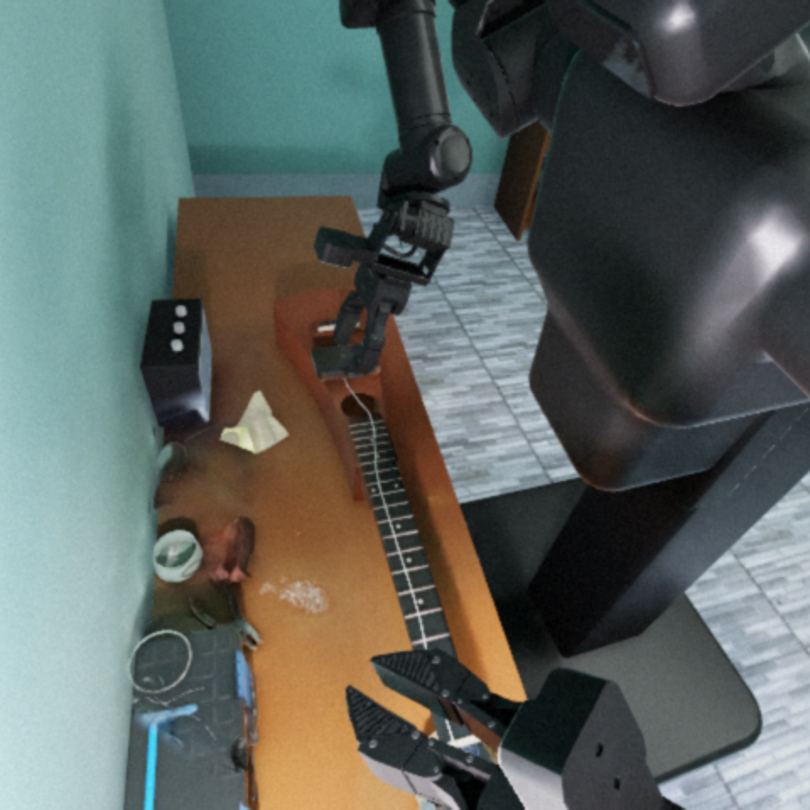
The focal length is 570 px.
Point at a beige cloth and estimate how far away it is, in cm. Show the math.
Position in the image: (248, 432)
Edges: (229, 442), (273, 413)
Apparent size = sqrt((273 - 229)^2 + (442 - 413)^2) = 53 px
True size ≈ 8.9 cm
Distance = focal length * true size / apparent size = 570 * 8.9 / 53 = 95.7 cm
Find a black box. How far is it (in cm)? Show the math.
Position in the image: (174, 334)
Edges: (176, 299), (176, 426)
Apparent size = 426 - 299 = 127 px
True size ≈ 21.0 cm
Distance = focal length * true size / apparent size = 570 * 21.0 / 127 = 94.3 cm
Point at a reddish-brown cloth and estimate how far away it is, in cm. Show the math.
Position in the image: (232, 545)
Edges: (204, 559), (254, 545)
Apparent size = sqrt((254 - 204)^2 + (559 - 545)^2) = 52 px
True size ≈ 6.8 cm
Distance = focal length * true size / apparent size = 570 * 6.8 / 52 = 74.5 cm
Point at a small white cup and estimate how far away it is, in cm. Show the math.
Position in the image: (178, 562)
Edges: (169, 533), (185, 580)
Apparent size = sqrt((185 - 169)^2 + (580 - 533)^2) = 50 px
True size ≈ 6.7 cm
Distance = focal length * true size / apparent size = 570 * 6.7 / 50 = 76.4 cm
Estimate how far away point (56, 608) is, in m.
0.440
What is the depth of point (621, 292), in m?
0.403
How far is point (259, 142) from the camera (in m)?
2.404
